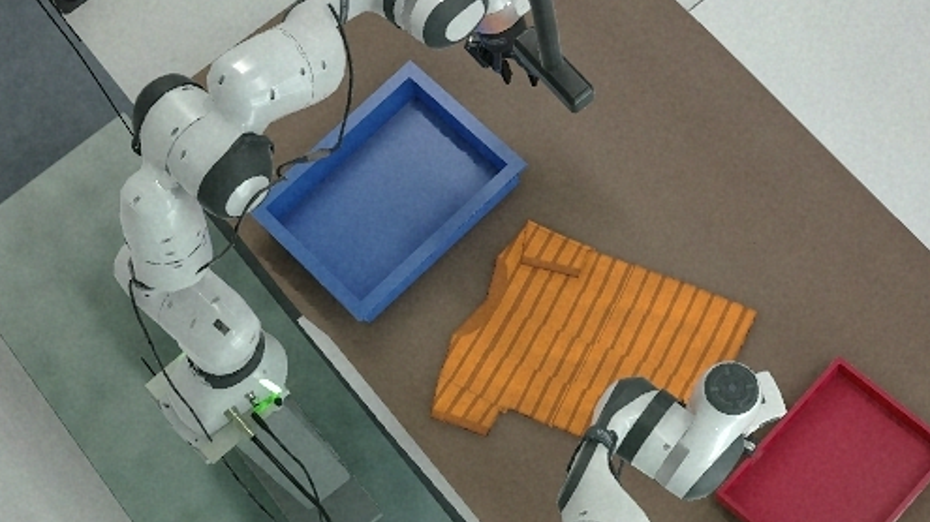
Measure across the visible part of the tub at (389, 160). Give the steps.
Actual span ≈ 36.6 cm
Edge pixels: (306, 268), (471, 113)
Apparent span = √((471 − 306)² + (268 − 113)²) = 226 px
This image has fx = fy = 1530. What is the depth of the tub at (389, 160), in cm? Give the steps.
Depth = focal length × actual span ÷ apparent span = 1530 × 36.6 ÷ 226 = 247.8 cm
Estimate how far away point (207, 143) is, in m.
1.94
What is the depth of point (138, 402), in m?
3.28
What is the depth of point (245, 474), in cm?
319.3
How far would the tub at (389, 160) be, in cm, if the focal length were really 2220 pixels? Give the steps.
Depth = focal length × actual span ÷ apparent span = 2220 × 36.6 ÷ 226 = 359.5 cm
